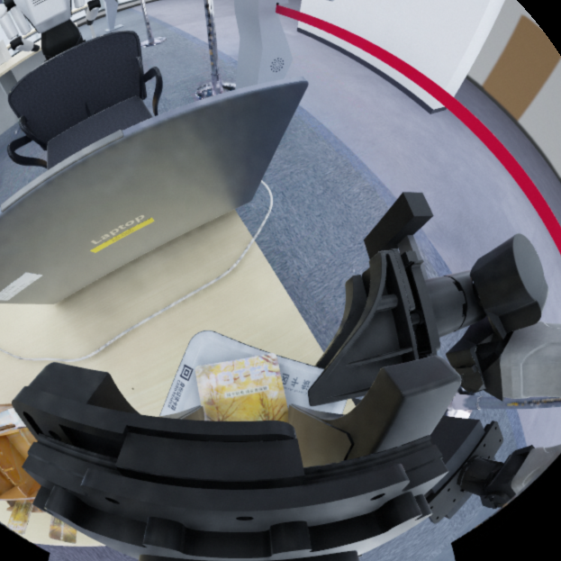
how much distance between gripper fingers and the grey laptop located at (80, 221)
Answer in millimetres. Tell me briefly. Roughly 181 mm.
